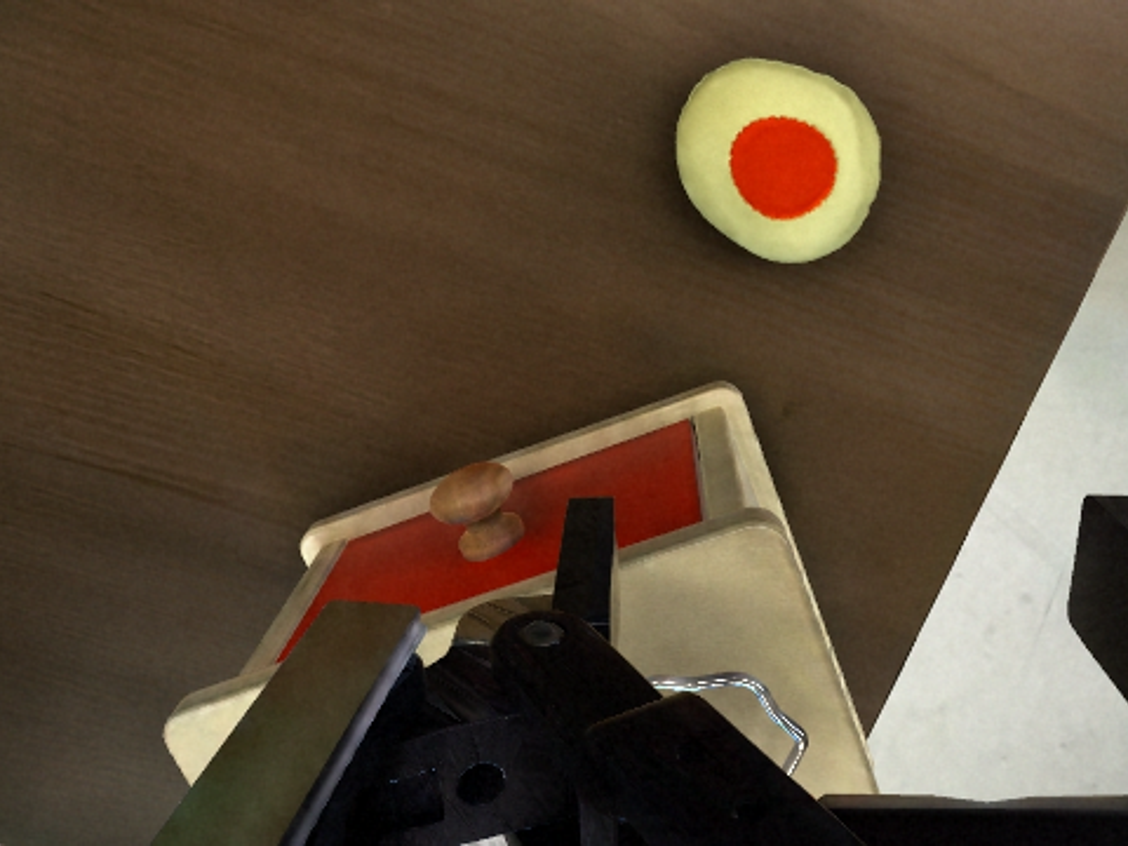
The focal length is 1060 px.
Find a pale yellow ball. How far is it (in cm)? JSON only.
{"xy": [771, 182], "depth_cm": 27.0}
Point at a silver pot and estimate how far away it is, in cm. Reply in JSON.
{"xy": [788, 767], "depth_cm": 20.8}
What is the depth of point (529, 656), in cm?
11.1
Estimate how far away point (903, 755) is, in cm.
121.2
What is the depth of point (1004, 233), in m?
0.31
